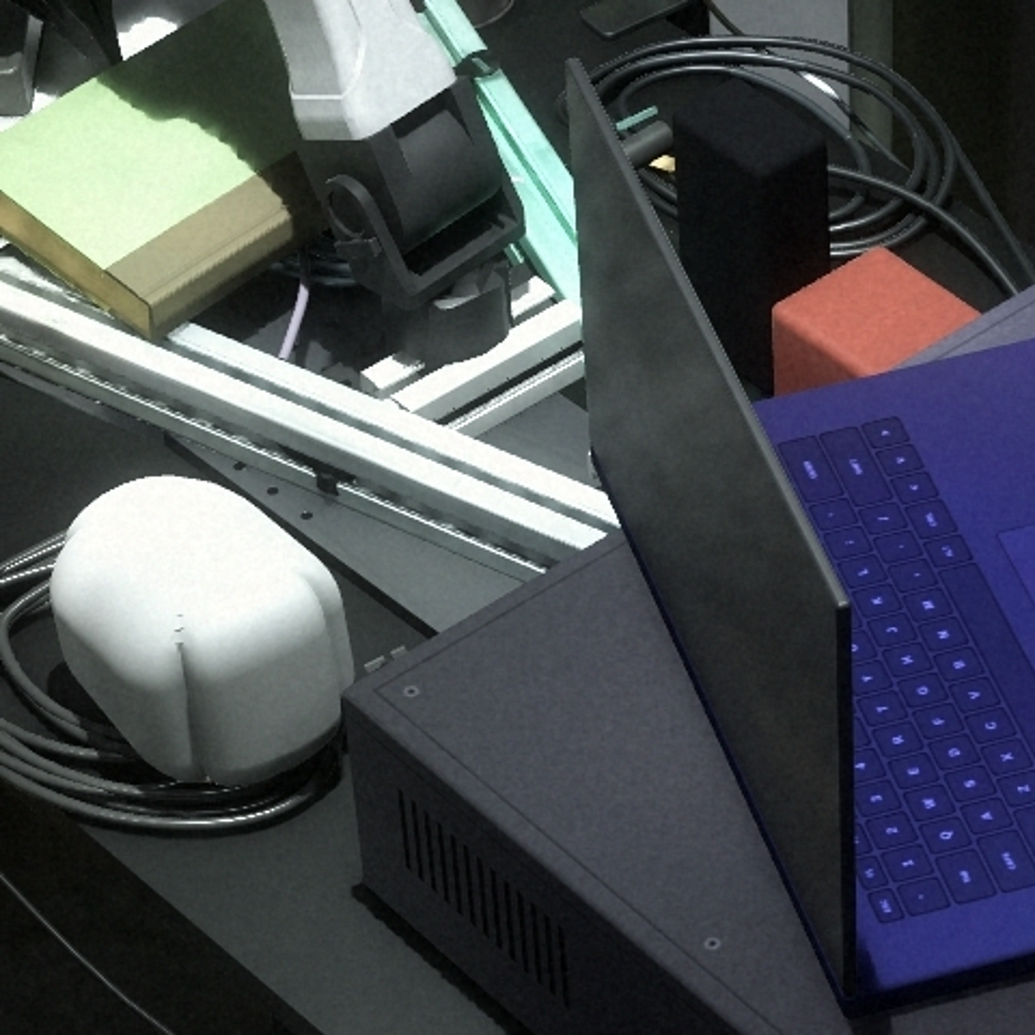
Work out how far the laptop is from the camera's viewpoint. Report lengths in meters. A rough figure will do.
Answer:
Roughly 2.0 m.
